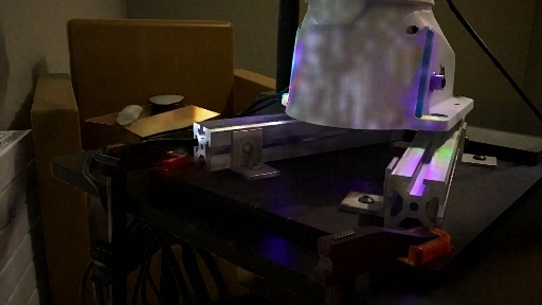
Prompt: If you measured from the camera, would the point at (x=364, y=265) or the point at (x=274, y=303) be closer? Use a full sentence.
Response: Comparing the point at (x=364, y=265) with the point at (x=274, y=303), the nearer to the camera is the point at (x=364, y=265).

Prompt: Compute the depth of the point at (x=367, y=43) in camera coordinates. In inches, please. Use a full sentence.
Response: Along the camera's viewing axis, the point at (x=367, y=43) is 16.4 inches out.

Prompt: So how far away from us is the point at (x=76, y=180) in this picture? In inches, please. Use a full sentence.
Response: The point at (x=76, y=180) has a depth from the camera of 20.3 inches.

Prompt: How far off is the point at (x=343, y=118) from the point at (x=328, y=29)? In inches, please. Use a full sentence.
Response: distance from the point at (x=328, y=29) to the point at (x=343, y=118) is roughly 3.1 inches

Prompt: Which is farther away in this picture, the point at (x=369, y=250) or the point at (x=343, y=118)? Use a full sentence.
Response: Of the point at (x=369, y=250) and the point at (x=343, y=118), the one farther from the camera is the point at (x=343, y=118).

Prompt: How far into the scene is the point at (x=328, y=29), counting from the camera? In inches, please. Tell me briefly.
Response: The point at (x=328, y=29) sits 16.9 inches from the camera.

